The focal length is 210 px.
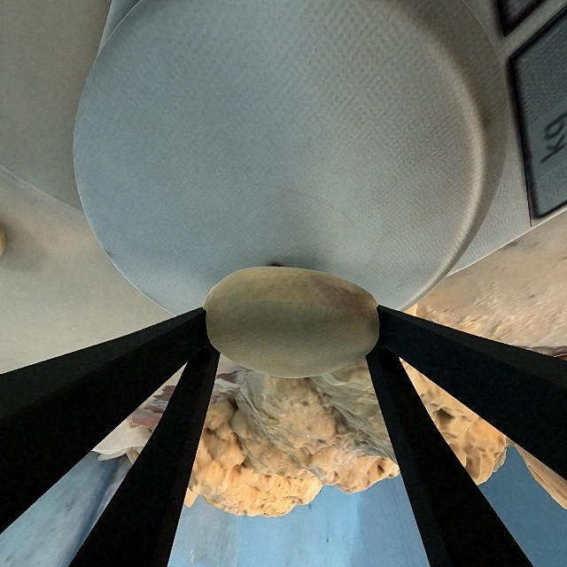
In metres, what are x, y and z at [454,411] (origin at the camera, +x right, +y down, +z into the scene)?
(0.141, 0.106, 0.176)

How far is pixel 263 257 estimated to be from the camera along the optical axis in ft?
0.284

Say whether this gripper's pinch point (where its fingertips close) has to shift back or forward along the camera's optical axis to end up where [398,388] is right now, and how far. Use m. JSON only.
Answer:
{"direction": "back", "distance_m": 0.019}

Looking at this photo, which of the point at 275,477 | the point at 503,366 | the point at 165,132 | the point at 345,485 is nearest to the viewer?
the point at 503,366

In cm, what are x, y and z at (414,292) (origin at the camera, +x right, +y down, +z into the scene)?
(6.2, 0.4, 10.2)

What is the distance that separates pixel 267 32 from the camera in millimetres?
44

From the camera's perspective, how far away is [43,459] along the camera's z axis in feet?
0.069

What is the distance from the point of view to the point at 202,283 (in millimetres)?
97

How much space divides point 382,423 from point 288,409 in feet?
0.292

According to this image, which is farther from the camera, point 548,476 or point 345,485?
point 345,485

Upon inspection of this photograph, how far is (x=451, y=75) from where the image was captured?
0.049 meters

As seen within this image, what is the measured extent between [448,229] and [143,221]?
109mm

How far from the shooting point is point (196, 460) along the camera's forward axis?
1.003 feet

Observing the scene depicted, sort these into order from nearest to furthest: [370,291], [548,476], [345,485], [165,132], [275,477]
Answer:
[165,132]
[370,291]
[548,476]
[345,485]
[275,477]

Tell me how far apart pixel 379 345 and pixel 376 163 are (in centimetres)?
5.3

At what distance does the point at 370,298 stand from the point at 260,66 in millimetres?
65

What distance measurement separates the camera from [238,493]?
0.326 meters

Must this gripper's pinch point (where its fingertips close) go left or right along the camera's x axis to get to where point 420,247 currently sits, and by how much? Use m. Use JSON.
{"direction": "right", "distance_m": 0.050}

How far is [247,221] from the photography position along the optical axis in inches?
2.96

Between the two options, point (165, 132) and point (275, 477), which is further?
point (275, 477)

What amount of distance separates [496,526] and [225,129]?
10.4 cm

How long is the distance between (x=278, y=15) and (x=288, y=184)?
0.108 feet

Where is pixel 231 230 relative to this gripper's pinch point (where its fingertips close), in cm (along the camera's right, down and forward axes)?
(-2.2, -3.2, 0.2)

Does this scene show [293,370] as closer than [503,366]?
No

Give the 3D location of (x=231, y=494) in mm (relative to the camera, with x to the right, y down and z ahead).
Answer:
(-77, 315, 318)

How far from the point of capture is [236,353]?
0.064 meters

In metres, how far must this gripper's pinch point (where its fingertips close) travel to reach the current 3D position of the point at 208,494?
0.401
